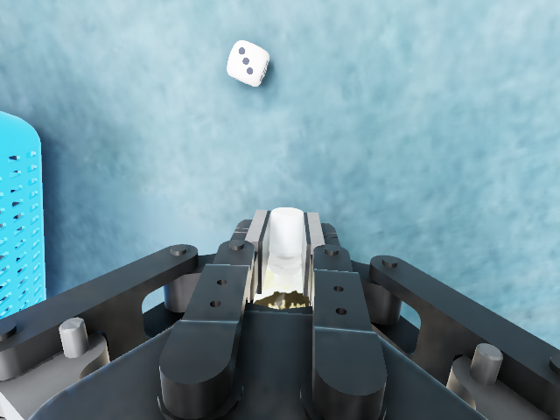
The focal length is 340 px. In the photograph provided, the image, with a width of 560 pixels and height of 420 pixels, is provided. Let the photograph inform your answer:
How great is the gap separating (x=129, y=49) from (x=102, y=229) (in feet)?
0.354

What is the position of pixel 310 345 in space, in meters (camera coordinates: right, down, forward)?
(0.007, 0.029, 0.073)

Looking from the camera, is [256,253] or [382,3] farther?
[382,3]

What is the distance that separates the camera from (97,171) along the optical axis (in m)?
0.202

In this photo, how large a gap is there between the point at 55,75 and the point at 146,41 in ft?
0.185

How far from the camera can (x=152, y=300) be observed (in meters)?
0.223

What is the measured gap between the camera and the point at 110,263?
0.713 ft

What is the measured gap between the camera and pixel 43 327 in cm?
7.4

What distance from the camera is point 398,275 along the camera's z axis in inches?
3.95

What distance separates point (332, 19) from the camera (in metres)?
0.176

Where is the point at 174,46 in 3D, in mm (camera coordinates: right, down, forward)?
(-57, -89, 183)

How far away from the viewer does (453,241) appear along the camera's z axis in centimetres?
20.3

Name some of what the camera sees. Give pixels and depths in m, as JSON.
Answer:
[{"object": "white die", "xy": [252, 61], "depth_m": 0.166}]

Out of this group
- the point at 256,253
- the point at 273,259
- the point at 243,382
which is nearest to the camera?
the point at 243,382

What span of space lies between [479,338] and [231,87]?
0.164 metres

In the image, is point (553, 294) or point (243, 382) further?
point (553, 294)

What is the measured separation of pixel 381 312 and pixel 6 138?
18.1 cm

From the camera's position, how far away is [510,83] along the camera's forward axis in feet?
0.591
